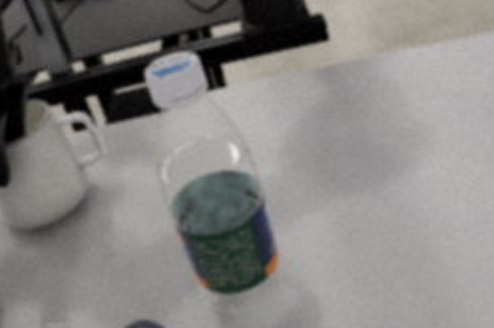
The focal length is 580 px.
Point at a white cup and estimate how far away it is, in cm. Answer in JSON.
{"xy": [52, 177], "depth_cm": 50.5}
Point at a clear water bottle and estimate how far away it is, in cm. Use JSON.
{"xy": [218, 243], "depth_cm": 33.7}
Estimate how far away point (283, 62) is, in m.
2.187
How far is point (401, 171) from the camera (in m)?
0.455
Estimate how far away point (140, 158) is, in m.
0.574
